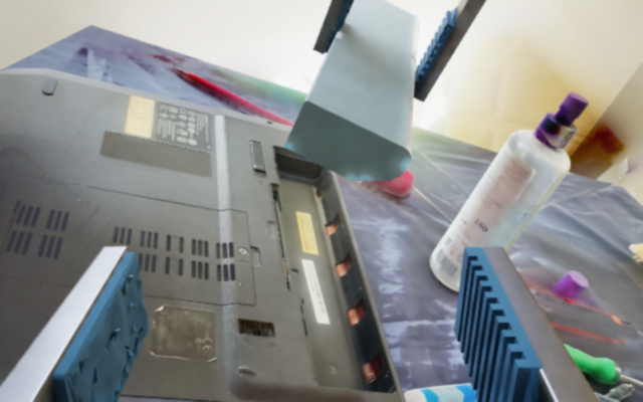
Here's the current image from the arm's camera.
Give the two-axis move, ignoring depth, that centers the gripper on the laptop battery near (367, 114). Right by 0.022 m, then up by 0.013 m
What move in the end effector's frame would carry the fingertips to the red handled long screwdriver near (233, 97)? Left by 0.081 m, then down by 0.071 m, then forward by 0.432 m
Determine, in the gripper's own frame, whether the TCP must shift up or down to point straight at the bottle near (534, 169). Down
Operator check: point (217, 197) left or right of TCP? Left
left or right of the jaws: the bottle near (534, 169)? Right
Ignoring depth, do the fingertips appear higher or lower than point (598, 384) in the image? Higher
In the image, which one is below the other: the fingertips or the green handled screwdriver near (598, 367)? The green handled screwdriver near (598, 367)
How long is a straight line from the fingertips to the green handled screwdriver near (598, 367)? 0.380 m
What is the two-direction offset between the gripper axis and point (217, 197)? Left by 0.063 m, then down by 0.079 m
